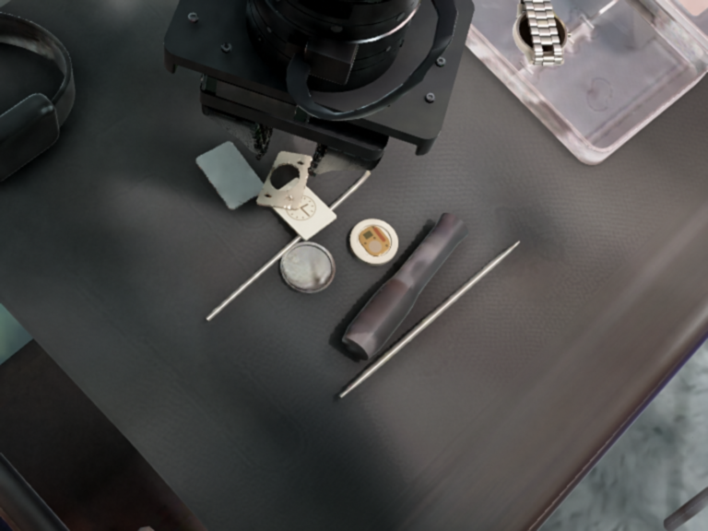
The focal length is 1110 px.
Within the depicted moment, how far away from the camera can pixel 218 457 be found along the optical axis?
0.45 metres

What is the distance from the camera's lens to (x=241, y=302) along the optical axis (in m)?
0.48

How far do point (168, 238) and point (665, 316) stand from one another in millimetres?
223

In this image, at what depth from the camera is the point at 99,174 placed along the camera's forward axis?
0.49 meters

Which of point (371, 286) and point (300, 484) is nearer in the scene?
point (300, 484)

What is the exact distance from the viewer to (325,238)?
50.0 cm

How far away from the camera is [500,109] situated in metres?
0.54

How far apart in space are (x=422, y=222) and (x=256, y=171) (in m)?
0.08

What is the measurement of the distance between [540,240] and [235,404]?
0.16 meters

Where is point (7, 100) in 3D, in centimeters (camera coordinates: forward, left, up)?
(50.0, 15.6, 7.4)

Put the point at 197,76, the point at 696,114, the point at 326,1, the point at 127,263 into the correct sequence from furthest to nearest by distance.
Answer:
the point at 696,114 → the point at 197,76 → the point at 127,263 → the point at 326,1

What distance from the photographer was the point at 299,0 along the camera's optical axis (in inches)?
13.68

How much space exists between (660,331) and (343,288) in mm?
141

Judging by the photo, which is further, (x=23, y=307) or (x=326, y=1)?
(x=23, y=307)

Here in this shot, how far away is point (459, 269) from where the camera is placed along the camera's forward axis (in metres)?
0.51

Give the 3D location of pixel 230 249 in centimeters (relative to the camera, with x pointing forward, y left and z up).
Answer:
(49.0, 5.5, 0.7)

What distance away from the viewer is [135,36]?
1.719 feet
